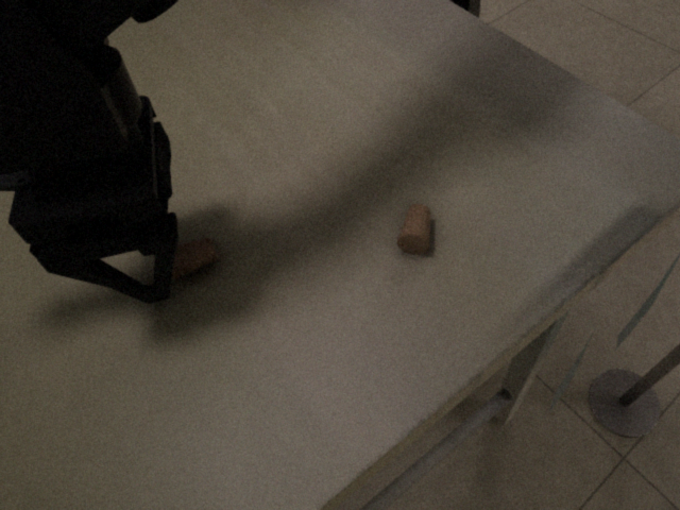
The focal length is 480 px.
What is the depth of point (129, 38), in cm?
51.1
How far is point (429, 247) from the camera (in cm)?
35.2
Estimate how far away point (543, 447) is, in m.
0.968
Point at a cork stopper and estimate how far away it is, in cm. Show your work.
Position in the image: (415, 217)
Edges: (412, 254), (416, 204)
Apparent size = sqrt((416 - 412)^2 + (254 - 204)^2) = 50 px
Actual size: about 3.7 cm
Depth = focal length * actual size / apparent size = 480 * 3.7 / 50 = 35.5 cm
